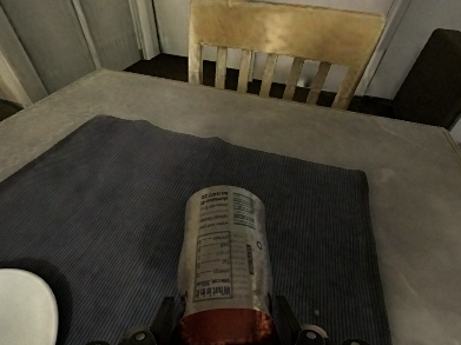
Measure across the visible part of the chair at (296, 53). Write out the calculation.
Actual size ~ 40.8 cm
Edge pixels: (188, 41), (368, 62)
Size in the image = sqrt((368 - 188)**2 + (62 - 41)**2) = 181 px
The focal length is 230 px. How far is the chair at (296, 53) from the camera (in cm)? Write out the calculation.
Distance from the camera = focal length * actual size / size in the image = 230 * 40.8 / 181 = 51.8 cm
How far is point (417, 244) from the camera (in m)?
0.25
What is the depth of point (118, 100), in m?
0.45
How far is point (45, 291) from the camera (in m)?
0.19
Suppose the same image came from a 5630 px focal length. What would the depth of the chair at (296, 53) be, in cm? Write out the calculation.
Distance from the camera = focal length * actual size / size in the image = 5630 * 40.8 / 181 = 1269.1 cm
